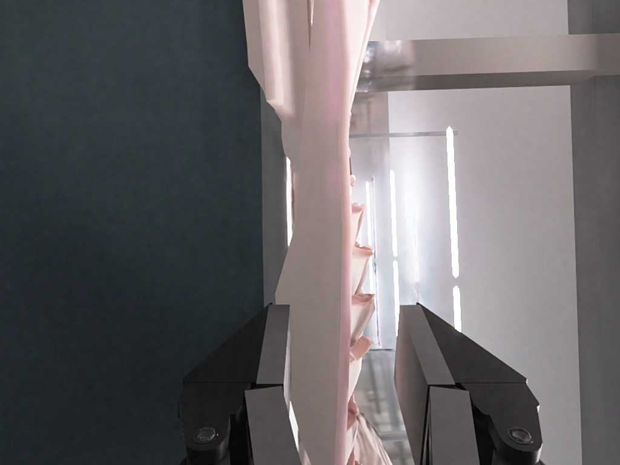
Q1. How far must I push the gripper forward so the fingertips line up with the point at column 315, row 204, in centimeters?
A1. About 2.1 cm.

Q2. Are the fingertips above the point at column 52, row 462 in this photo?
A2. Yes.

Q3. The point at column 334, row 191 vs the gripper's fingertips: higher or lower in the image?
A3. Higher.

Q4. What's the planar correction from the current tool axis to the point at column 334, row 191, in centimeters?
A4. Left 0.3 cm, up 4.3 cm.

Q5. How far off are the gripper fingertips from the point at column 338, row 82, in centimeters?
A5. About 7.8 cm.

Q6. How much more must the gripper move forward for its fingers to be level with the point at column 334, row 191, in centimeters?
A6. About 1.5 cm.

